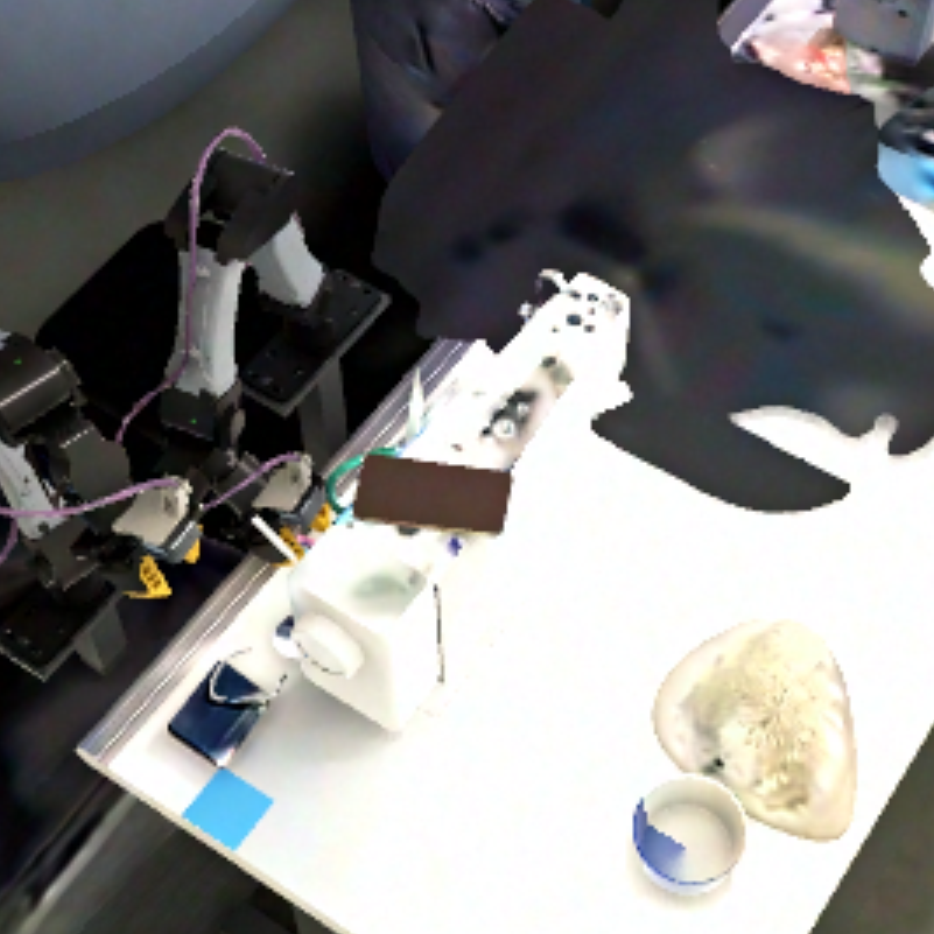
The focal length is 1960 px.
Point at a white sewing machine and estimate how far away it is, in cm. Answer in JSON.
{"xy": [453, 585], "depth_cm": 201.8}
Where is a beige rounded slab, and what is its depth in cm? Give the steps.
Location: (771, 732)
Edge pixels: (685, 657), (856, 774)
Apparent size = sqrt((856 - 685)^2 + (774 - 657)^2) = 207 px
True size ≈ 22.3 cm
Depth = focal length * true size / apparent size = 1960 * 22.3 / 207 = 211.1 cm
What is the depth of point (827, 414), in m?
2.36
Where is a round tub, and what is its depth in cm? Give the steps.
Location: (687, 837)
Edge pixels: (647, 874), (730, 791)
Apparent size = sqrt((730 - 647)^2 + (874 - 791)^2) = 117 px
True size ≈ 12.7 cm
Depth = focal length * true size / apparent size = 1960 * 12.7 / 117 = 212.8 cm
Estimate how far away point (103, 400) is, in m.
2.74
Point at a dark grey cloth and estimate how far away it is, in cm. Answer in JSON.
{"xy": [785, 218], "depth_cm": 247.8}
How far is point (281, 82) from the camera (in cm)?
368.8
